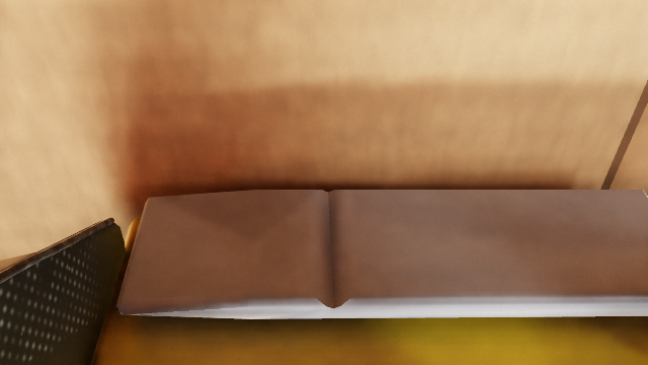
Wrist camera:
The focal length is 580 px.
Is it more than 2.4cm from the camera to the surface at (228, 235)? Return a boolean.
true
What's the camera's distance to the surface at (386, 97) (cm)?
6.4cm
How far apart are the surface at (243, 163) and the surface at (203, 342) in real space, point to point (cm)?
2.1cm
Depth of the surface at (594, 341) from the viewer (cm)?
6.2cm
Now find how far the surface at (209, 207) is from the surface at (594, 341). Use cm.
4.4cm
